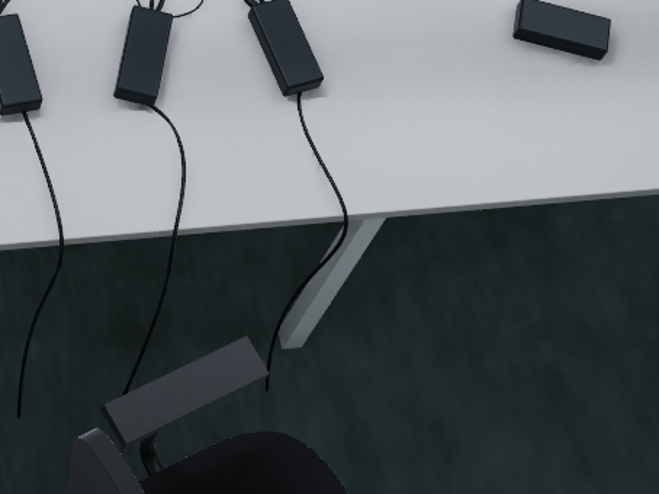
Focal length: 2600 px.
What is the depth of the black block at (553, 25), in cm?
441.5
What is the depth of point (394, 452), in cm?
481.1
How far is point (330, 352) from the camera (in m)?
4.866
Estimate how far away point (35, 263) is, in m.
4.803
